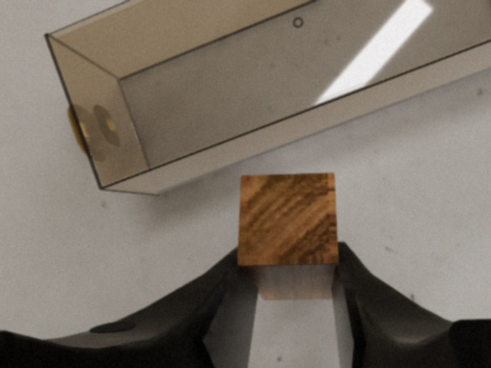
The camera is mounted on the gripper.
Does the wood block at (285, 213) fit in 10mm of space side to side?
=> no
